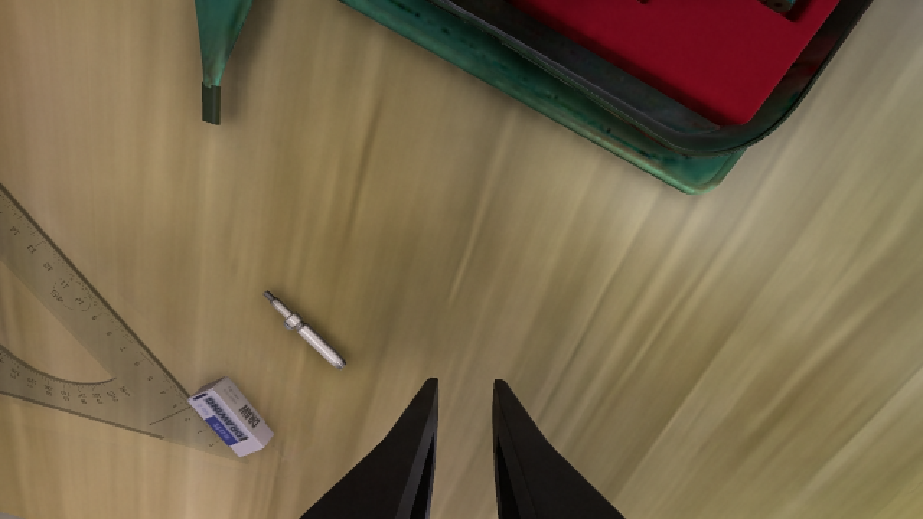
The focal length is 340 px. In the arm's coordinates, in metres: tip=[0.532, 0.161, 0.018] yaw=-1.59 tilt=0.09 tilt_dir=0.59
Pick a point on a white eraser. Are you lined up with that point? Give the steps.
White eraser: at (234, 430)
Where the gripper would land: (472, 310)
Offset right in the image ≈ -0.123 m
Offset up in the image ≈ -0.071 m
Image right, in the arm's axes = (cos(yaw), sin(yaw)) = (cos(-1.59), sin(-1.59)) = (-0.019, -1.000)
Image up, in the arm's axes = (-sin(yaw), cos(yaw)) = (1.000, -0.019)
Move = offset right · image right + offset up · image up = -0.123 · (-0.019, -1.000) + (-0.071) · (1.000, -0.019) = (-0.069, 0.124) m
New position = tip + move = (0.532, 0.161) + (-0.069, 0.124) = (0.463, 0.285) m
Distance to move = √((-0.069)² + 0.124²) = 0.142 m
Lined up (within 0.02 m)? 0.142 ≥ 0.02, so no
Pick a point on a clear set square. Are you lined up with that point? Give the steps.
Clear set square: at (81, 309)
Where the gripper would land: (472, 310)
Offset right in the image ≈ -0.195 m
Offset up in the image ≈ -0.009 m
Image right, in the arm's axes = (cos(yaw), sin(yaw)) = (cos(-1.59), sin(-1.59)) = (-0.019, -1.000)
Image up, in the arm's axes = (-sin(yaw), cos(yaw)) = (1.000, -0.019)
Move = offset right · image right + offset up · image up = -0.195 · (-0.019, -1.000) + (-0.009) · (1.000, -0.019) = (-0.005, 0.195) m
New position = tip + move = (0.532, 0.161) + (-0.005, 0.195) = (0.527, 0.356) m
Distance to move = √((-0.005)² + 0.195²) = 0.195 m
Lined up (within 0.02 m)? 0.195 ≥ 0.02, so no
